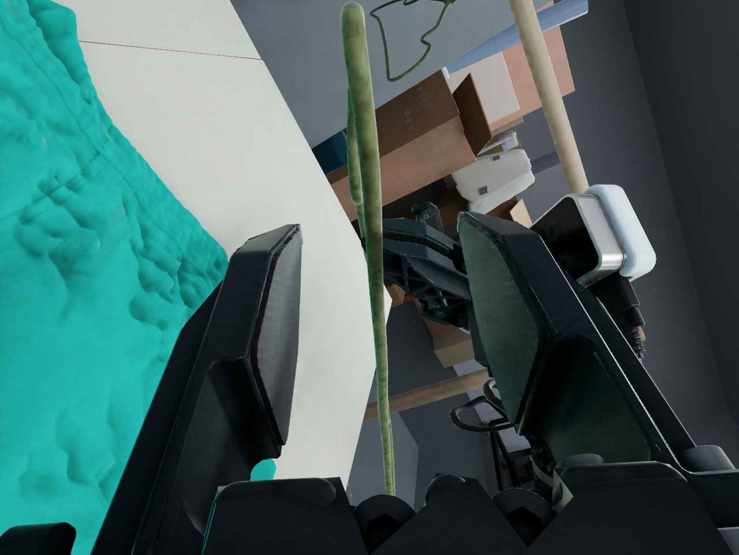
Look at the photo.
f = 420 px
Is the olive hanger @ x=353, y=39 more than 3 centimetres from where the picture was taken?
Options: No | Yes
Yes
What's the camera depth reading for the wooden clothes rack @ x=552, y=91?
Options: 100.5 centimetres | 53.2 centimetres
53.2 centimetres
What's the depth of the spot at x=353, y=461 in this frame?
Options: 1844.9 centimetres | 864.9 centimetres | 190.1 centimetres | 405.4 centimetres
190.1 centimetres
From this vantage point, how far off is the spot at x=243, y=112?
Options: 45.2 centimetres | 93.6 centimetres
45.2 centimetres
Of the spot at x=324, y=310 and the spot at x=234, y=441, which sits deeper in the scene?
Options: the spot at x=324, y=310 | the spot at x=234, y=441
the spot at x=324, y=310
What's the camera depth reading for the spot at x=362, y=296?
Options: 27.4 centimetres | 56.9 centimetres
56.9 centimetres
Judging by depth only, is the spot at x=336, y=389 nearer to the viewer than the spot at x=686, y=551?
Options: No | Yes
No
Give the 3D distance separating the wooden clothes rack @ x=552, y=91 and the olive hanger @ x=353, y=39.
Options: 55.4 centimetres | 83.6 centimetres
55.4 centimetres
